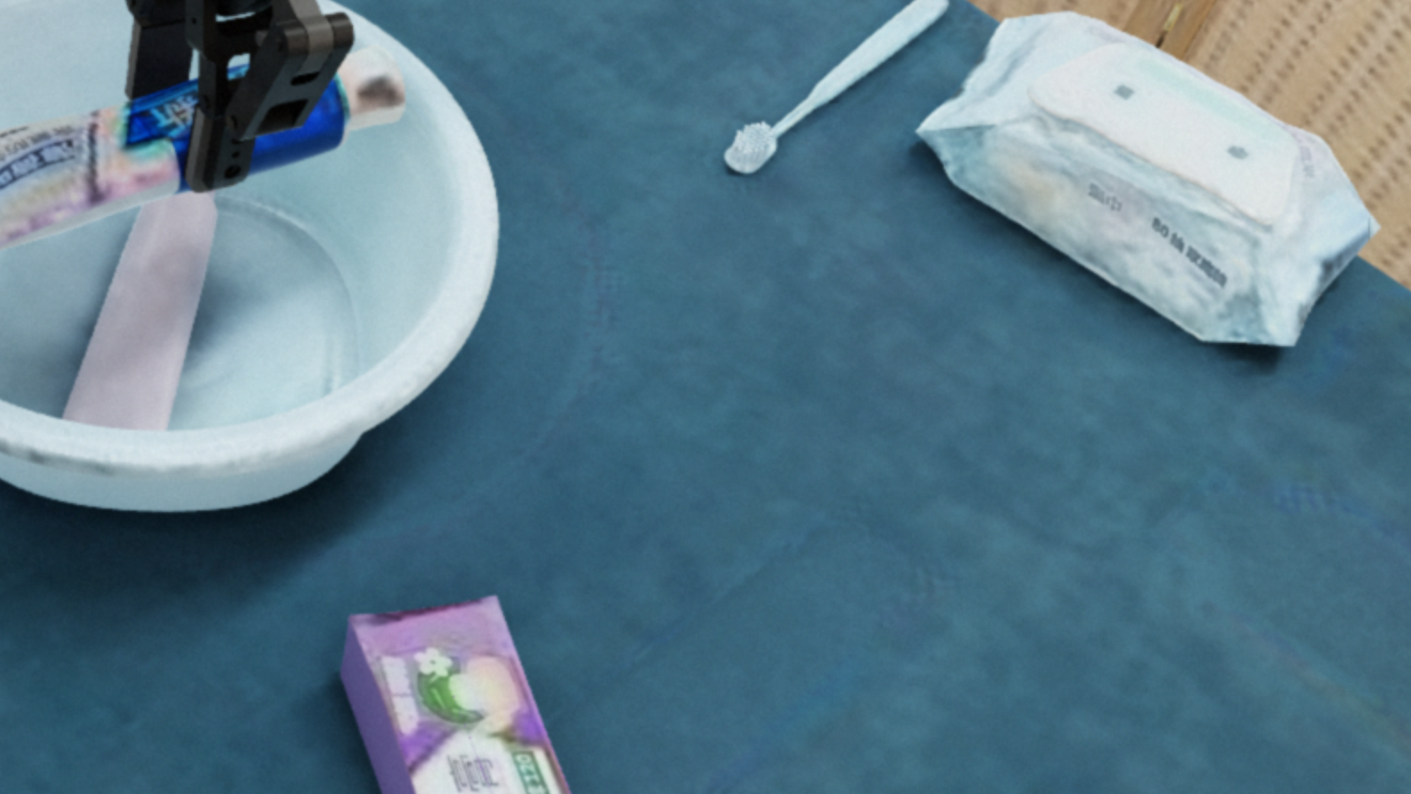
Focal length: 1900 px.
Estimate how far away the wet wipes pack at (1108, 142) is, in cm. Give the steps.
True span ≈ 19.4 cm
Endpoints: (977, 60), (1330, 282)
Span in the image = √((1330 − 977)² + (282 − 60)²) = 417 px
Depth = focal length × true span ÷ span in the image = 1900 × 19.4 ÷ 417 = 88.4 cm
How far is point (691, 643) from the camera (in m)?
0.739
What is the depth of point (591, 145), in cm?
88.6
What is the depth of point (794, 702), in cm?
73.2
